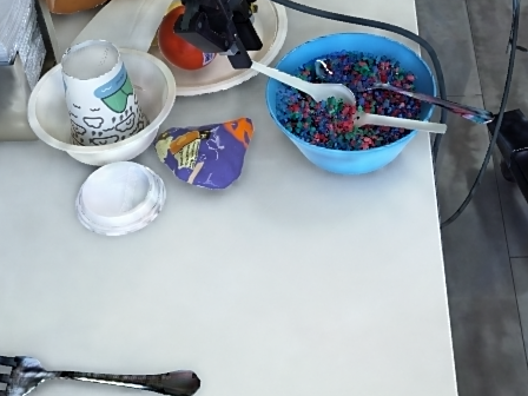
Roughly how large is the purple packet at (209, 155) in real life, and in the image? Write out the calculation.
Physical span ≈ 8.6 cm
Edge pixels: (163, 163), (246, 150)
Apparent span = √((246 - 163)² + (163 - 150)²) = 84 px
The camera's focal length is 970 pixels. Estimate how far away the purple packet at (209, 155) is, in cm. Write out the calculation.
Depth = focal length · physical span / apparent span = 970 · 8.6 / 84 = 99.3 cm
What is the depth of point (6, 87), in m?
1.002
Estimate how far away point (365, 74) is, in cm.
103.1
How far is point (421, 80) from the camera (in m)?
1.022
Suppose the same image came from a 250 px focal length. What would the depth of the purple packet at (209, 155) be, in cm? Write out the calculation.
Depth = focal length · physical span / apparent span = 250 · 8.6 / 84 = 25.6 cm
